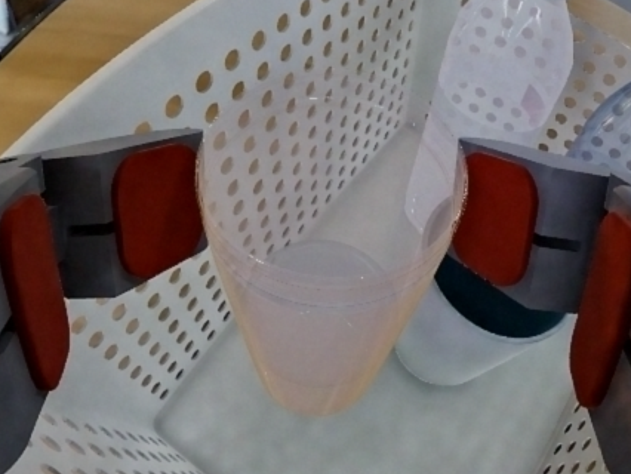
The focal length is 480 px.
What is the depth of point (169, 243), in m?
0.116
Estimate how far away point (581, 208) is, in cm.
9.4
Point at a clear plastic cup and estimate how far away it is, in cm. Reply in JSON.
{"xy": [381, 184], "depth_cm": 16.6}
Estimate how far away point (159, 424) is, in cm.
28.1
